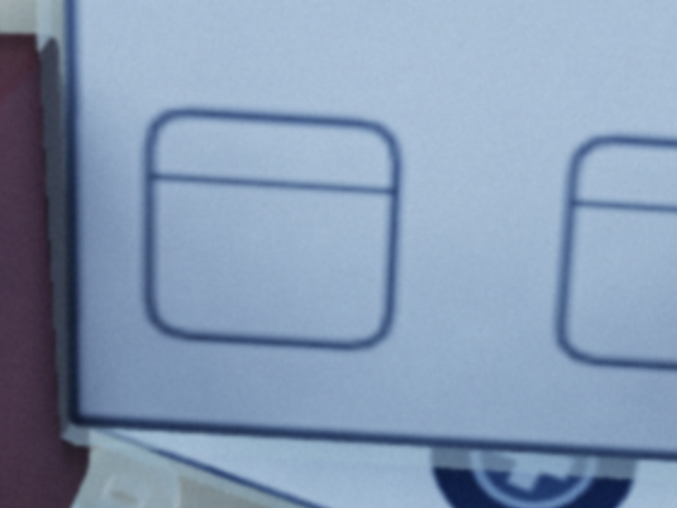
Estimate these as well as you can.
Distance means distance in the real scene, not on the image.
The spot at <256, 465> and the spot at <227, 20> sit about 4.3 cm from each other.
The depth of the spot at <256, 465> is 10.7 cm.
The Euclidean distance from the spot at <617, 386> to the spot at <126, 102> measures 2.4 cm.
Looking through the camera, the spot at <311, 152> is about 7.2 cm away.
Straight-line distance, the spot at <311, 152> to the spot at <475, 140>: 0.7 cm.
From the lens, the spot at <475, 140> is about 7.1 cm away.
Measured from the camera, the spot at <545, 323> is 7.3 cm away.
